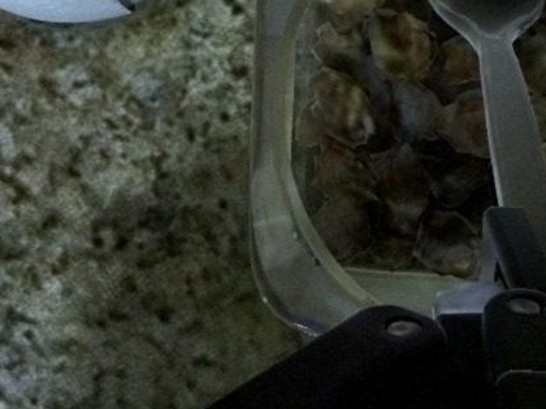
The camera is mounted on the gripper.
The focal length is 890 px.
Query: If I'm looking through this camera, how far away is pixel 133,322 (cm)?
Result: I'd estimate 35.8 cm.
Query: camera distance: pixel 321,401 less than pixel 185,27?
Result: yes
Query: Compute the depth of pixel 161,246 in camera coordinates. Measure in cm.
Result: 35.4 cm, roughly.
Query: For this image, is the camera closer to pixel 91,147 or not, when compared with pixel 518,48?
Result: no
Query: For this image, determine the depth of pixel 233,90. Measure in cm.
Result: It's 34.6 cm away.
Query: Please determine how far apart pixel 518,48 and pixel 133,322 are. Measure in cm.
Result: Around 18.3 cm.
